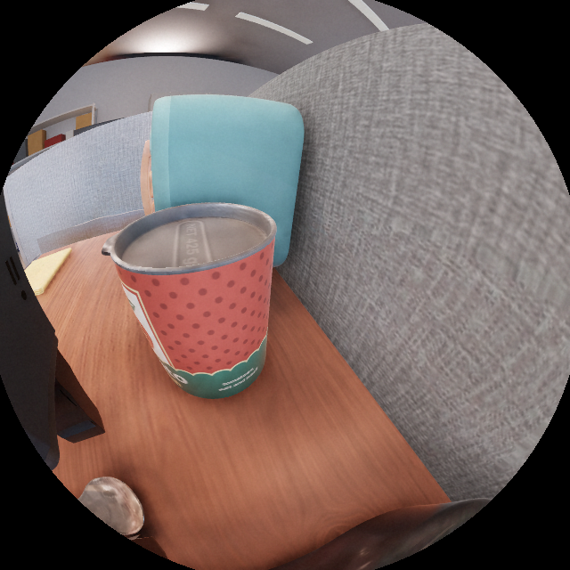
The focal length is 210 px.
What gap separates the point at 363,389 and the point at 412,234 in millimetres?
91

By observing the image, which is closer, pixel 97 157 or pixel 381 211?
pixel 381 211

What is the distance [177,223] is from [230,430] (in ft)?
0.350

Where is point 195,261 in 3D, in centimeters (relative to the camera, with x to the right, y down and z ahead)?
(-3.0, -0.8, 6.3)

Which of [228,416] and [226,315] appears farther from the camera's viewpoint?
[228,416]

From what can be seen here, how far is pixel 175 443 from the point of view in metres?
0.069

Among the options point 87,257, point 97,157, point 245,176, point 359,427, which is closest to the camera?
point 359,427

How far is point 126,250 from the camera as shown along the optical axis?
2.57 inches

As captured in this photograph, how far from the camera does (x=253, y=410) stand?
93mm

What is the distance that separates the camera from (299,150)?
12.0cm

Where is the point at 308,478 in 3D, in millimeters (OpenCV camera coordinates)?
(11, 90, 65)

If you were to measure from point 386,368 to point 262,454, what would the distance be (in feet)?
0.268

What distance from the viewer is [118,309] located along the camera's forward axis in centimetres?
13.1

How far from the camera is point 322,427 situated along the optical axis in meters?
0.088

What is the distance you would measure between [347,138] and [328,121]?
0.024 m

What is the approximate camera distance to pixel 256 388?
103 millimetres

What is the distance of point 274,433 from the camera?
0.084m
